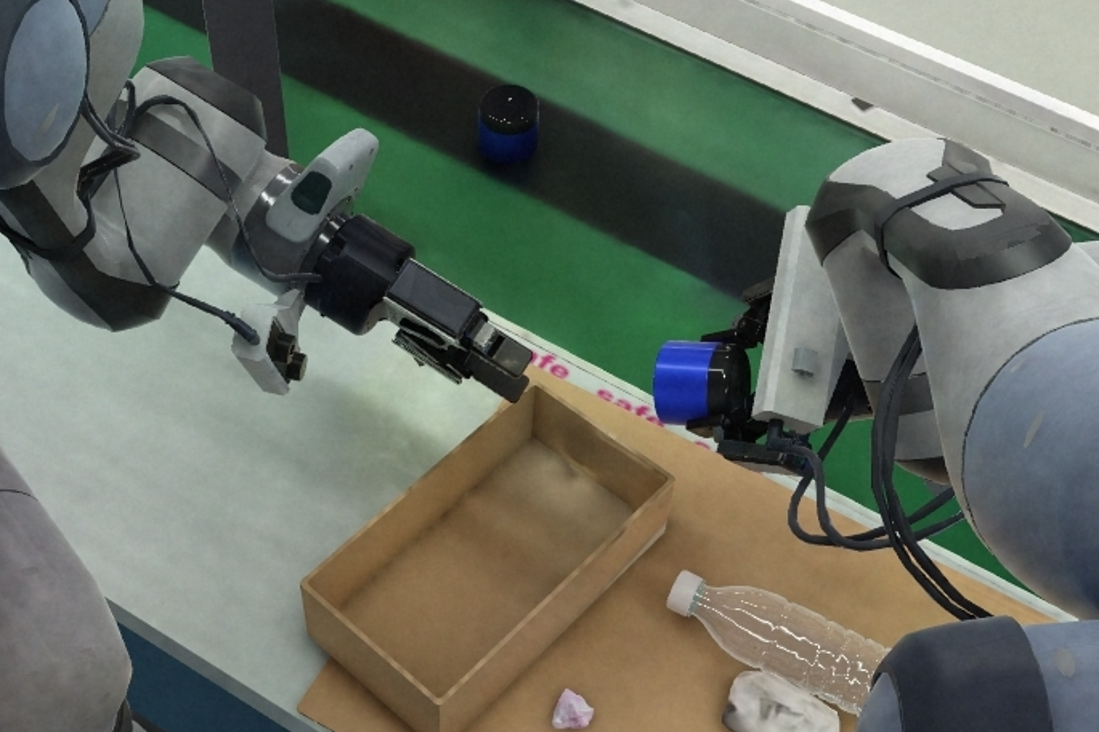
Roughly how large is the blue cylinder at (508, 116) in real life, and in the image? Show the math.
True span: about 7.7 cm
Edge pixels: (508, 83), (508, 163)
Apparent span = 163 - 83 = 80 px
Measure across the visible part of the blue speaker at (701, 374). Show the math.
True span: about 5.3 cm
Edge pixels: (701, 341), (701, 417)
Apparent span = 417 - 341 = 76 px
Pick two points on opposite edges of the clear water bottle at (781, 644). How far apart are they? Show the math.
True span: about 5.6 cm
Edge pixels: (769, 672), (800, 605)
Apparent span = sqrt((800 - 769)^2 + (672 - 605)^2) = 74 px
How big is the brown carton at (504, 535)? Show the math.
True span: about 27.5 cm
Edge pixels: (358, 679), (610, 432)
Apparent span = sqrt((610 - 358)^2 + (679 - 432)^2) = 353 px
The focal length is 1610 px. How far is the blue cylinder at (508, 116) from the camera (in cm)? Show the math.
Depth = focal length * true span / apparent span = 1610 * 7.7 / 80 = 155.0 cm
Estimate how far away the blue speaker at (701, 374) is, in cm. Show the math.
Depth = focal length * true span / apparent span = 1610 * 5.3 / 76 = 112.3 cm
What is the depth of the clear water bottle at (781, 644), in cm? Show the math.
Depth = focal length * true span / apparent span = 1610 * 5.6 / 74 = 121.8 cm
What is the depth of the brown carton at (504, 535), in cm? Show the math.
Depth = focal length * true span / apparent span = 1610 * 27.5 / 353 = 125.4 cm
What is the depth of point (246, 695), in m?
1.229
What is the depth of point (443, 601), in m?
1.256
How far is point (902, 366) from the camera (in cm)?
70.8
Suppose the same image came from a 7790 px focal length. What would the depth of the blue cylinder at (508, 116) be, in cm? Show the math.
Depth = focal length * true span / apparent span = 7790 * 7.7 / 80 = 749.8 cm
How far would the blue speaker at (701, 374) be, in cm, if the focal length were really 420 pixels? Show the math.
Depth = focal length * true span / apparent span = 420 * 5.3 / 76 = 29.3 cm
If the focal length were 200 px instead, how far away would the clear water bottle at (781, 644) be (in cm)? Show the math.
Depth = focal length * true span / apparent span = 200 * 5.6 / 74 = 15.1 cm
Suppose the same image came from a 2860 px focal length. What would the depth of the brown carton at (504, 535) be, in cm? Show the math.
Depth = focal length * true span / apparent span = 2860 * 27.5 / 353 = 222.8 cm
